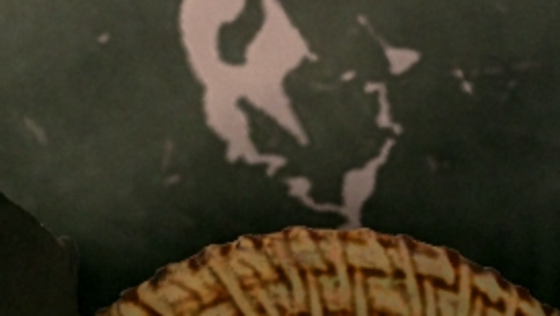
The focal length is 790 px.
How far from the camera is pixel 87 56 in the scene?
11.2cm

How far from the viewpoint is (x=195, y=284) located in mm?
103

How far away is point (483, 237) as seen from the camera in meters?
0.11

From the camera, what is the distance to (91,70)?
0.11m

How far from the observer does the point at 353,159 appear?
0.362 feet

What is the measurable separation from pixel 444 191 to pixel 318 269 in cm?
2.1

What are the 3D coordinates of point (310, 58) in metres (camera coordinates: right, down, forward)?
(0.004, -0.014, 0.111)

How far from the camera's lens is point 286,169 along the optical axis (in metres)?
0.11

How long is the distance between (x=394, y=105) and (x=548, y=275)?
0.03 meters

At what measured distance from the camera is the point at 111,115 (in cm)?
11.2

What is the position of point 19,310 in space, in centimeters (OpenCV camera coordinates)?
(-2.8, 1.6, 8.9)

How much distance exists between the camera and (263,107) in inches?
4.37

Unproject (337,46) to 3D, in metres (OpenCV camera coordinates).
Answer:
(0.008, -0.016, 0.111)

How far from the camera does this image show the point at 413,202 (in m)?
0.11
